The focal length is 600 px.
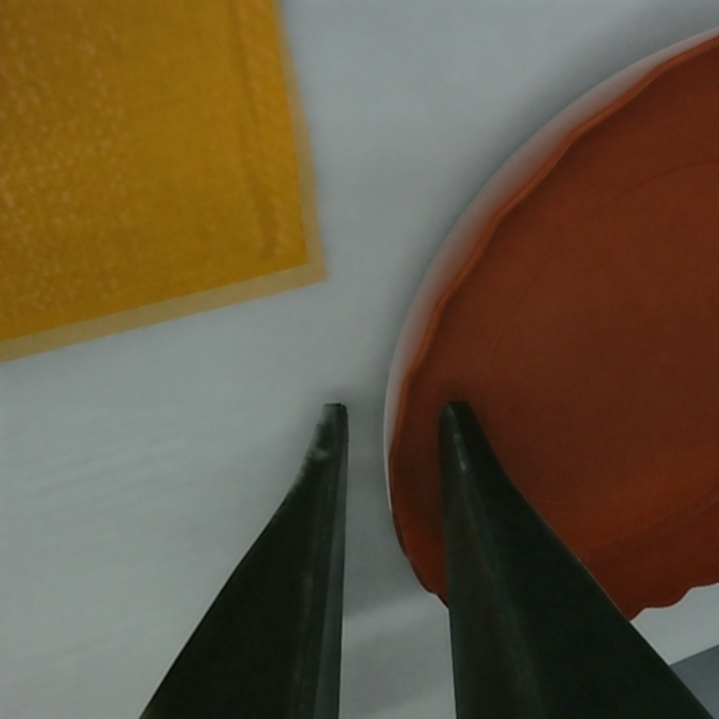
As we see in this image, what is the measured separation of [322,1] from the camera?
4.01 inches

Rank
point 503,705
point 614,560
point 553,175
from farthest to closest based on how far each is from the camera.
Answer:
point 614,560
point 553,175
point 503,705

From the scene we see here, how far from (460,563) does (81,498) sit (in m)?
0.086

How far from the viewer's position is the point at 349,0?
103mm

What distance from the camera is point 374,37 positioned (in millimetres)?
107

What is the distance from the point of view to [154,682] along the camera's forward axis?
17.7cm

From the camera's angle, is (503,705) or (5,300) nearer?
(503,705)

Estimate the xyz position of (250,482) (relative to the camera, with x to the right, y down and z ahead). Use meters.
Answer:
(-0.027, 0.031, 0.150)

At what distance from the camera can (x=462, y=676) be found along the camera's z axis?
116 millimetres

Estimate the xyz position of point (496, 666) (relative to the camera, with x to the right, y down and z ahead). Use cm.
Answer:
(2.1, 4.6, 9.0)

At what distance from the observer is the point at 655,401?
0.178 m

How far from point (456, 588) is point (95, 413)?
0.273ft

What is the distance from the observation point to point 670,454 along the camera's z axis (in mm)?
194

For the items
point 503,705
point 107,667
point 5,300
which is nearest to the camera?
point 503,705

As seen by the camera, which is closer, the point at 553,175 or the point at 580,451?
the point at 553,175

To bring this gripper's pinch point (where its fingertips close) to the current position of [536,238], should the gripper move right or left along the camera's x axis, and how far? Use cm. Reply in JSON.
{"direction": "right", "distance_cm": 3.2}

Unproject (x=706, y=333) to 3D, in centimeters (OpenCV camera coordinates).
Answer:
(9.8, -0.7, 17.0)

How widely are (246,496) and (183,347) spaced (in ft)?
0.151

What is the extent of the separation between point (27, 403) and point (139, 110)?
0.063 m

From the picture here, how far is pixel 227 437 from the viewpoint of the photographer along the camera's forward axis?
0.462ft

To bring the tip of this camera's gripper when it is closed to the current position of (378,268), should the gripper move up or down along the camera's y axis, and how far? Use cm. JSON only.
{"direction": "up", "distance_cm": 4.1}

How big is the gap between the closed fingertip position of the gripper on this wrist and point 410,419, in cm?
1.1

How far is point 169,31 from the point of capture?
0.095m

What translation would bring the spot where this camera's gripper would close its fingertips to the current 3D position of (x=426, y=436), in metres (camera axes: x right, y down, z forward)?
(0.009, -0.001, 0.014)

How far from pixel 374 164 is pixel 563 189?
4.4cm

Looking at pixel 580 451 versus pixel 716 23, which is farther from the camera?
pixel 580 451

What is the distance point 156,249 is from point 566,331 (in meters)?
0.100
